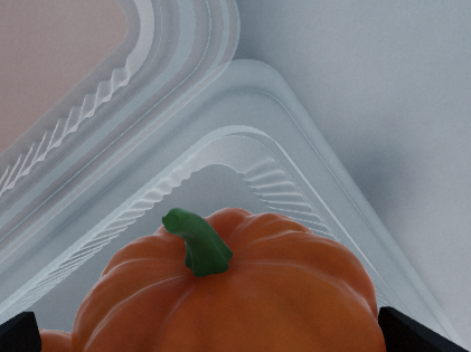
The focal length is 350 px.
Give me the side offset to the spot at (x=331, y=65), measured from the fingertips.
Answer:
Best guess: 4.4 centimeters to the right.
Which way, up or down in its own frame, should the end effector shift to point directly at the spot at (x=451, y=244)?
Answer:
It's down.
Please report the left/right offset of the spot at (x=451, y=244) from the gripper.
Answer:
About 11.6 centimeters to the right, I think.
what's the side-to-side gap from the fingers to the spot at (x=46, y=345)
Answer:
Something like 5.5 centimeters to the left.
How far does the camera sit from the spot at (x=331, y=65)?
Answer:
Around 12.5 centimeters.
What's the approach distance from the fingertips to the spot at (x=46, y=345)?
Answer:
Around 1.1 centimeters forward.
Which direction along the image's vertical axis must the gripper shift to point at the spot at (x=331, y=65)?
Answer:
Direction: up.
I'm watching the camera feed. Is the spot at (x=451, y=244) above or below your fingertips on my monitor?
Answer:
The spot at (x=451, y=244) appears above the fingertips in the frame.
